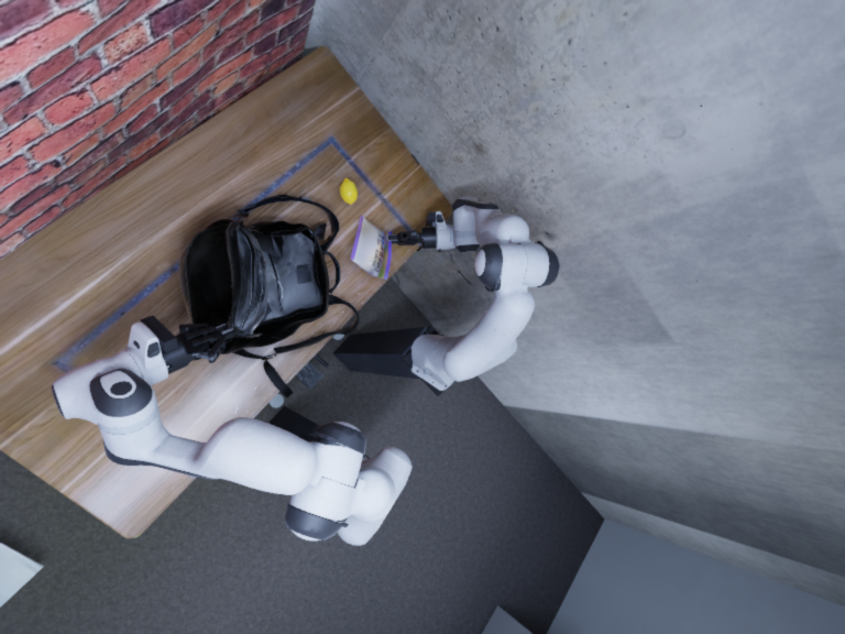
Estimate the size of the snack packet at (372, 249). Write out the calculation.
True size ≈ 15.5 cm
Edge pixels: (367, 272), (378, 229)
Size in the image = sqrt((378 - 367)^2 + (272 - 229)^2) = 44 px
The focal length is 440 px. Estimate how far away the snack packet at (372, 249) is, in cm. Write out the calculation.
Depth = focal length * true size / size in the image = 440 * 15.5 / 44 = 155.0 cm
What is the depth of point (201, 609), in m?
1.971
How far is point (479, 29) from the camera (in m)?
1.141
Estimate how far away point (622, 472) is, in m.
2.492
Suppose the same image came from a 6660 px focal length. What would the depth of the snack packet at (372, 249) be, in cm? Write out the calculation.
Depth = focal length * true size / size in the image = 6660 * 15.5 / 44 = 2346.1 cm
